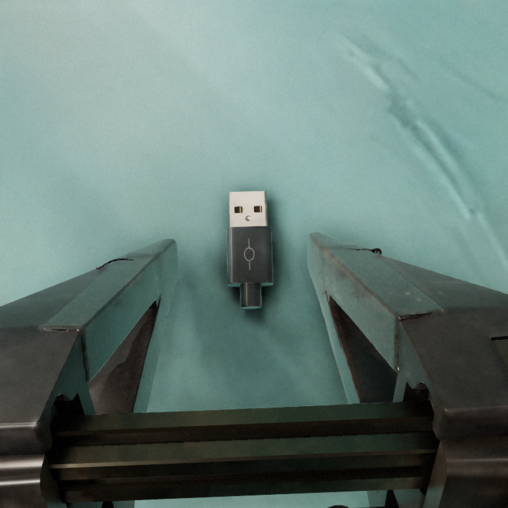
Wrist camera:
Along the gripper's pointing direction, how far is the fingertip plane from pixel 325,135? No need to be exact. Answer: 4 cm
If we only count the gripper's forward direction, how far is pixel 460,28 from the fingertips? No need to be exact. Answer: 7 cm
How far past the fingertips, in the pointing direction, is pixel 62,108? No need to be exact. Answer: 5 cm
What direction, left or right, puts the gripper in line with pixel 325,135? Answer: right
